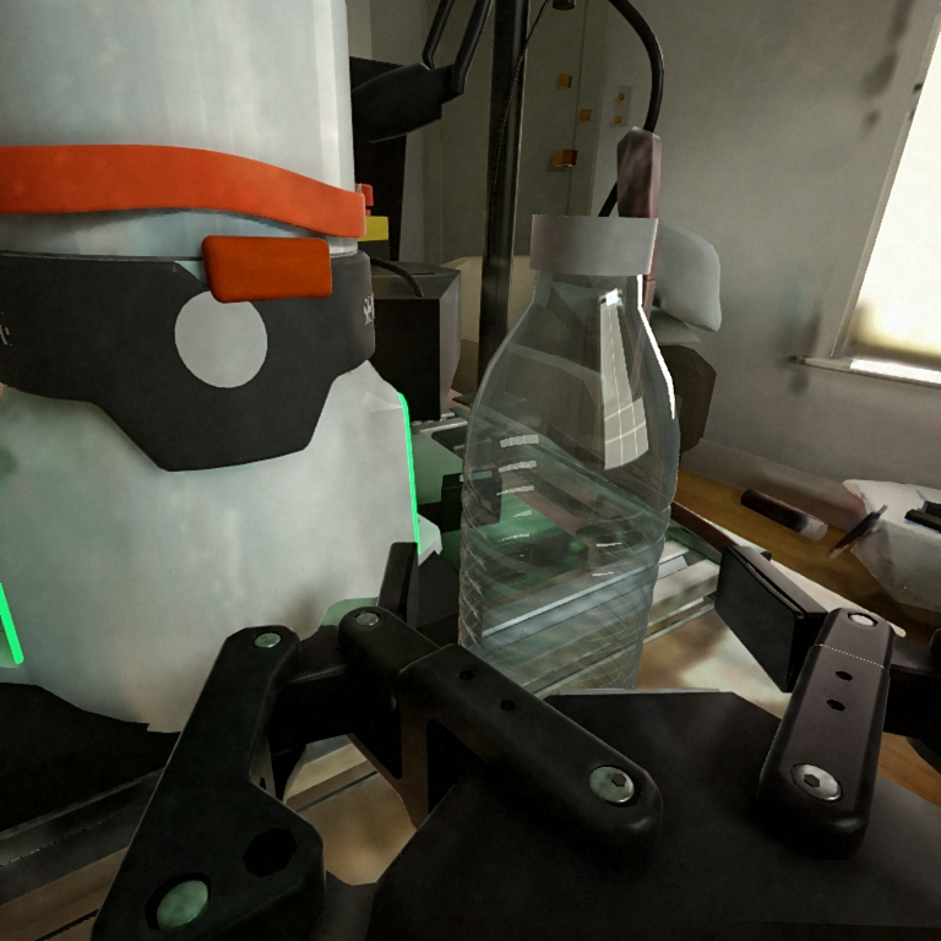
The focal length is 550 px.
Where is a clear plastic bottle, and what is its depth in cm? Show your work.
Location: (527, 581)
Edges: (463, 477), (674, 494)
Size in pixels = √((674 − 463)² + (494 − 477)²) = 212 px
Actual size ≈ 5.5 cm
Distance from the camera = focal length × actual size ÷ size in pixels = 550 × 5.5 ÷ 212 = 14.3 cm
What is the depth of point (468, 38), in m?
0.21
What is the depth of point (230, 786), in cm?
7.3
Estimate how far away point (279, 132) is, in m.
0.14
